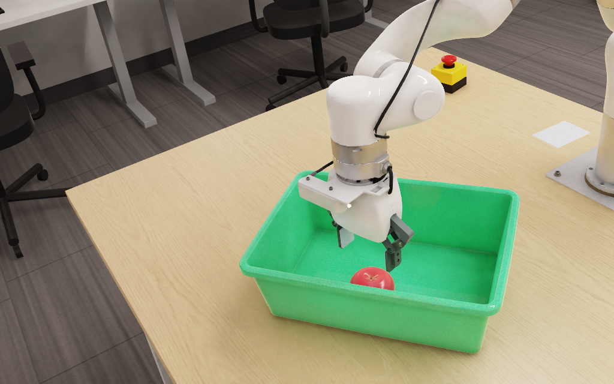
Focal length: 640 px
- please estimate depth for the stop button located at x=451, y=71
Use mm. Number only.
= 1653
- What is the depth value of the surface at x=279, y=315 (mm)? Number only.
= 1084
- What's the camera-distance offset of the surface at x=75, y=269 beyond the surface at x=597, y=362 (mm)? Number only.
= 1530
